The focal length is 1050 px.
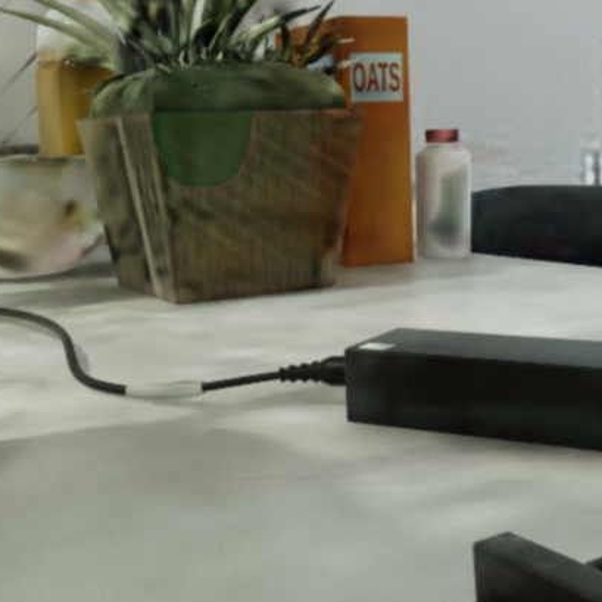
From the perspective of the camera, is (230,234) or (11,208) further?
(11,208)

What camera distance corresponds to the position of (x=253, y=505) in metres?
0.33

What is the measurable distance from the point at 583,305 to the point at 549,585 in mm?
504

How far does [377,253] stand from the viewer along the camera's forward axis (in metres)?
0.92

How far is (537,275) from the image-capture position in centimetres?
81.4

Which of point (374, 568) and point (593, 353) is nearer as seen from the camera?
point (374, 568)

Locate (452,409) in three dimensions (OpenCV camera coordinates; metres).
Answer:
(0.058, 0.041, 0.396)

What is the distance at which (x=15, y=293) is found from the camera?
838mm

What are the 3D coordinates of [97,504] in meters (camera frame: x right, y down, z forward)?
(-0.065, 0.065, 0.342)

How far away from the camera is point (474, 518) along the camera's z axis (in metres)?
0.31

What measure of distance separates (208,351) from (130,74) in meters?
0.30

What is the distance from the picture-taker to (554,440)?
37.6 centimetres

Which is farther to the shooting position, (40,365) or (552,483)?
(40,365)

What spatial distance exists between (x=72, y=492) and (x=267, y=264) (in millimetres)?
424

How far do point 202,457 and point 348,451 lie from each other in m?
0.05

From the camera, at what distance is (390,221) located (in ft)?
3.00

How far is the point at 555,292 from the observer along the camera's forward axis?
73.0cm
